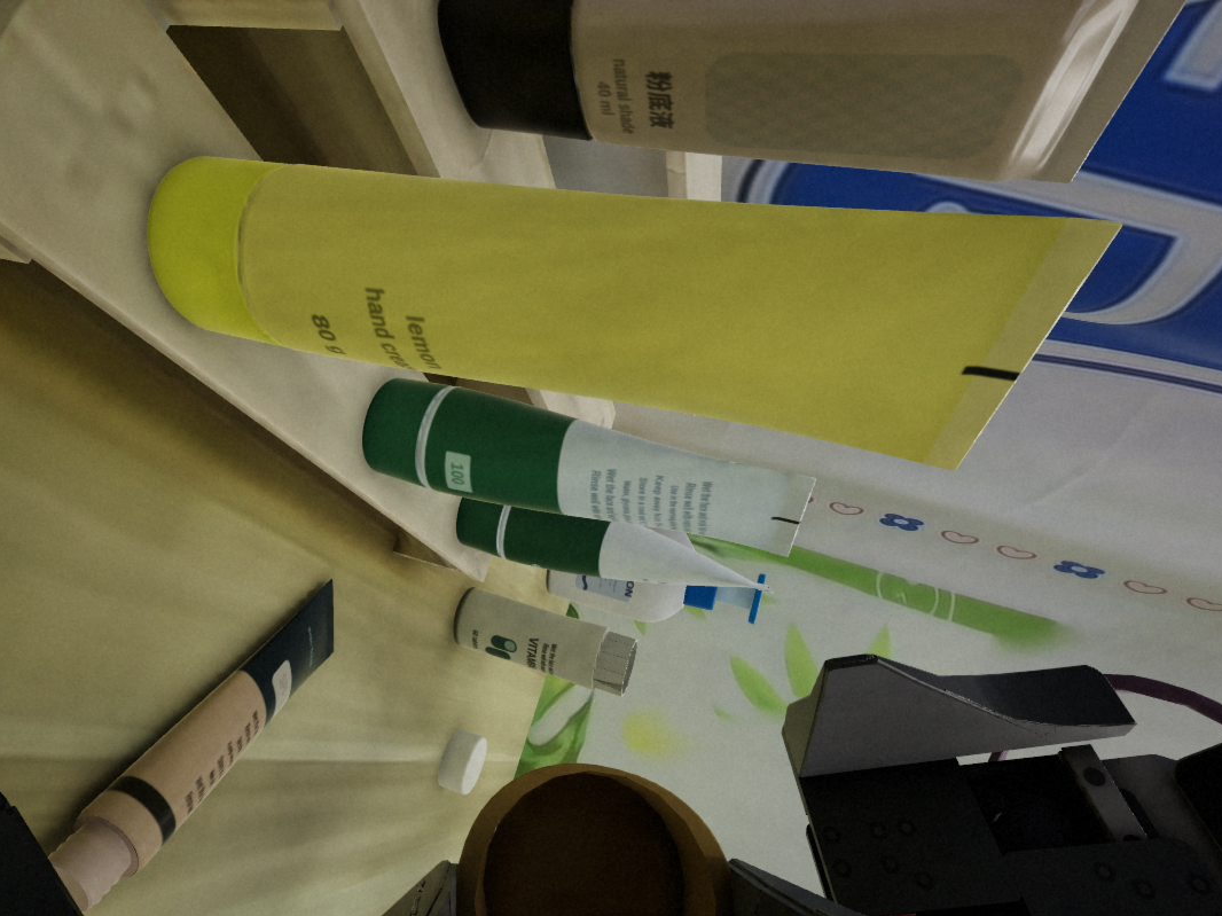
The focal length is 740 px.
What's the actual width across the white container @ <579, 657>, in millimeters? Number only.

36

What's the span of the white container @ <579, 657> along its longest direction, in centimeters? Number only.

11.4

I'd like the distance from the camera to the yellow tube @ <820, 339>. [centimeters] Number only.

10.9

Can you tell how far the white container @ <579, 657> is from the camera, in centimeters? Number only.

42.9

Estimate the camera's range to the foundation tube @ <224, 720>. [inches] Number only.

9.4

